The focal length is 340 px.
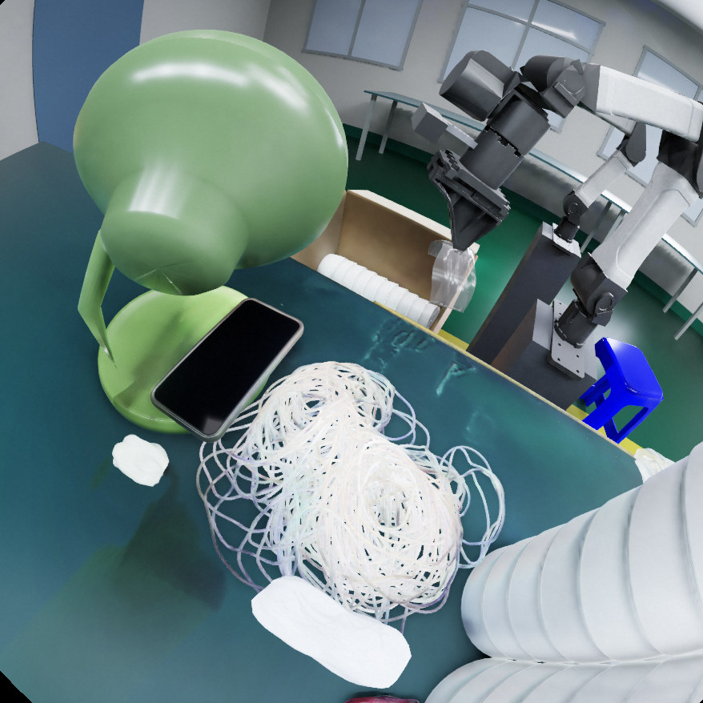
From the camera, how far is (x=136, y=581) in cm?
19.0

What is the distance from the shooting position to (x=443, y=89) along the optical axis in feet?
0.877

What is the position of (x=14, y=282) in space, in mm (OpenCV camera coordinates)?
(-529, -99, 340)

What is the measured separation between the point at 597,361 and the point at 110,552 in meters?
2.312

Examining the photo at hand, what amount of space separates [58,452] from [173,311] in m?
0.203

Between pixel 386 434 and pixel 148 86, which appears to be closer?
pixel 148 86

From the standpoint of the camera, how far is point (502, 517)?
28.9 centimetres

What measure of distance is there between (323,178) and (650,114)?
1.322 ft

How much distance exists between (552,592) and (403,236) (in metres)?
0.931

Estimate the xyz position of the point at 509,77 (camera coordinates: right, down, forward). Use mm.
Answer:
(155, -273, 235)

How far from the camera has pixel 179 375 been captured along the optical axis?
0.293 meters

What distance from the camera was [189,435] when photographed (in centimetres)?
28.7

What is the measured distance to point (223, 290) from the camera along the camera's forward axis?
1.276 ft

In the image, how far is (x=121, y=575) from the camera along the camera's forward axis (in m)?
0.189

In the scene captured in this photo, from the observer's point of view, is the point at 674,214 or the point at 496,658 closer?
the point at 496,658

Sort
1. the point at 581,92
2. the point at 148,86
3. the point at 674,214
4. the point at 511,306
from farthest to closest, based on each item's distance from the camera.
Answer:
the point at 511,306 > the point at 674,214 > the point at 581,92 > the point at 148,86

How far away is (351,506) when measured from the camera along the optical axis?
25.5 centimetres

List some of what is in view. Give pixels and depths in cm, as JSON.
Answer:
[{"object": "blue plastic stool", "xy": [632, 371], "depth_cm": 98.7}, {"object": "black phone", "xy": [247, 331], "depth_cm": 34.5}, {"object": "green desk appliance", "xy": [226, 109], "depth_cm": 11.1}]
